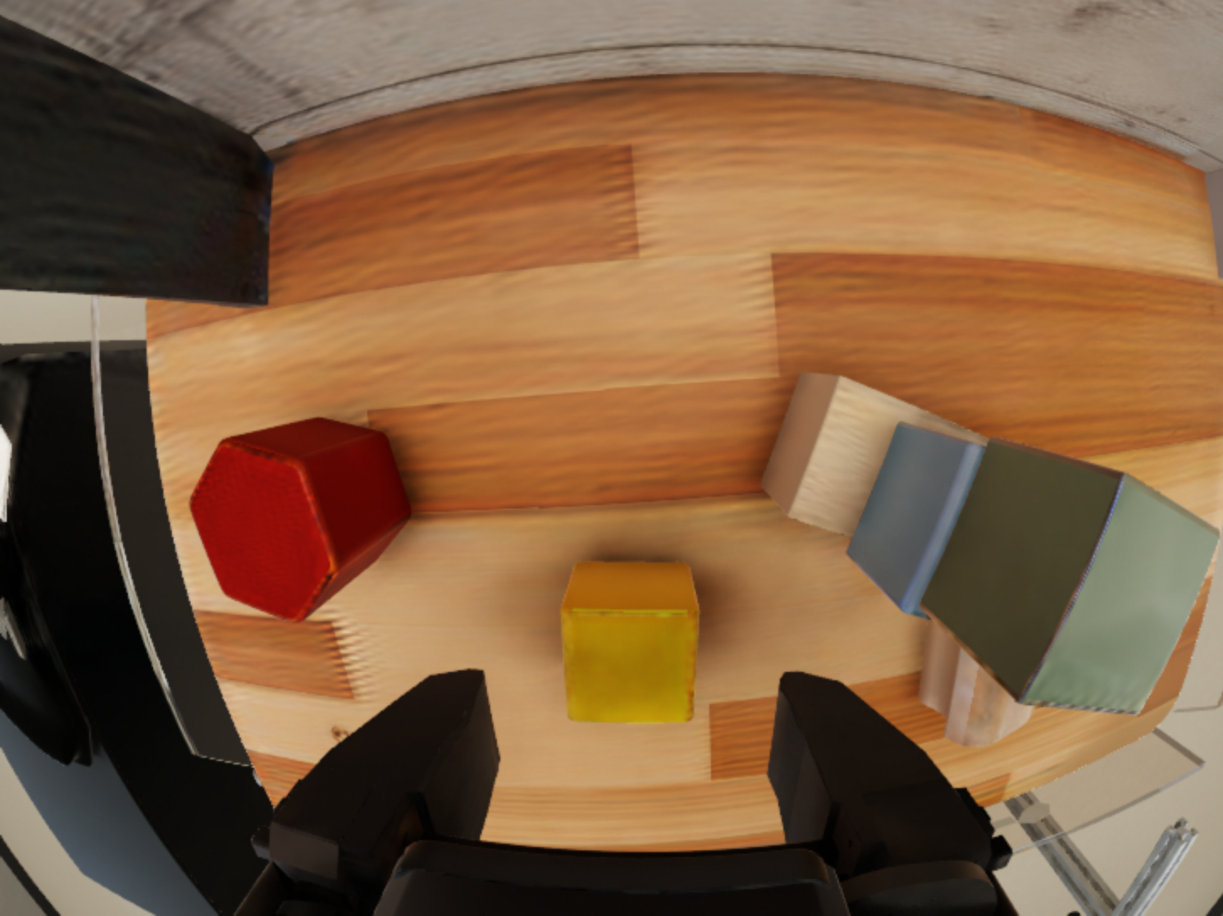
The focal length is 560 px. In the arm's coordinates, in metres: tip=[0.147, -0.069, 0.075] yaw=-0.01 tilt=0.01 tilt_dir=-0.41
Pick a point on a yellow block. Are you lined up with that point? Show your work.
Yellow block: pixel (652, 630)
Where the gripper would land: (635, 673)
Offset right in the image ~ 0.003 m
Offset up in the image ~ 0.011 m
Image right, in the arm's axes = (cos(yaw), sin(yaw)) = (cos(-0.01), sin(-0.01)) = (1.000, -0.010)
Image up, in the arm's axes = (-sin(yaw), cos(yaw)) = (0.010, 1.000)
Move = offset right * image right + offset up * image up = 0.003 * (1.000, -0.010) + 0.011 * (0.010, 1.000) = (0.003, 0.011) m
Goal = tip + move = (0.147, -0.069) + (0.003, 0.011) = (0.150, -0.058) m
Length of the move = sqrt(0.003**2 + 0.011**2) = 0.011 m
Lined up (within 0.02 m)? 0.011 < 0.02, so yes
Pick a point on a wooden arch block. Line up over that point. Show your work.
Wooden arch block: pixel (814, 479)
Where the gripper would land: (635, 673)
Offset right in the image ~ 0.035 m
Offset up in the image ~ 0.042 m
Image right, in the arm's axes = (cos(yaw), sin(yaw)) = (cos(-0.01), sin(-0.01)) = (1.000, -0.010)
Image up, in the arm's axes = (-sin(yaw), cos(yaw)) = (0.010, 1.000)
Move = offset right * image right + offset up * image up = 0.035 * (1.000, -0.010) + 0.042 * (0.010, 1.000) = (0.035, 0.042) m
Goal = tip + move = (0.147, -0.069) + (0.035, 0.042) = (0.182, -0.027) m
Length of the move = sqrt(0.035**2 + 0.042**2) = 0.055 m
Lined up already (within 0.02 m)? 0.055 >= 0.02, so no
